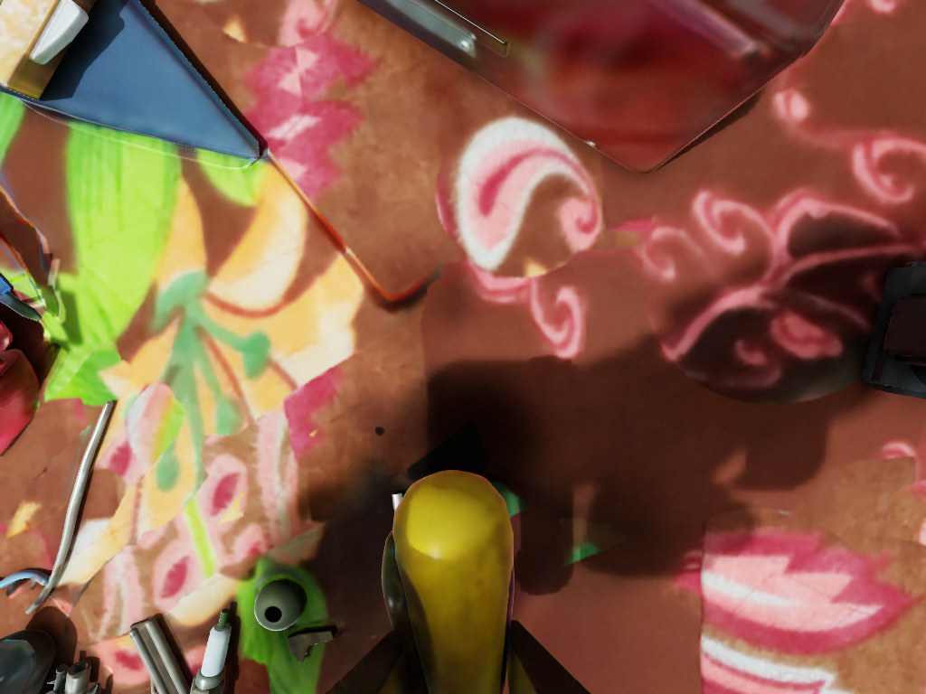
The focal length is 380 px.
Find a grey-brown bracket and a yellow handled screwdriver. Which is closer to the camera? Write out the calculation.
Grey-brown bracket: pixel (316, 636), depth ≈ 20.6 cm
Yellow handled screwdriver: pixel (461, 584), depth ≈ 9.6 cm
Compare the depths: 9.6 < 20.6
Closer to the camera: yellow handled screwdriver
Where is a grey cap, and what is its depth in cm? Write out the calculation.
Location: (274, 592)
Edge pixels: (261, 588), (295, 622)
Size in pixels = √((295 − 261)² + (622 − 588)²) = 48 px
Physical size ≈ 2.5 cm
Depth = focal length × physical size / size in pixels = 380 × 2.5 / 48 = 19.8 cm
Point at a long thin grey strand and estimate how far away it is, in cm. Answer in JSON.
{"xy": [78, 491], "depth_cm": 19.8}
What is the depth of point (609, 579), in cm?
20.8
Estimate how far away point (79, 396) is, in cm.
19.9
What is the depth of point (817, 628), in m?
0.211
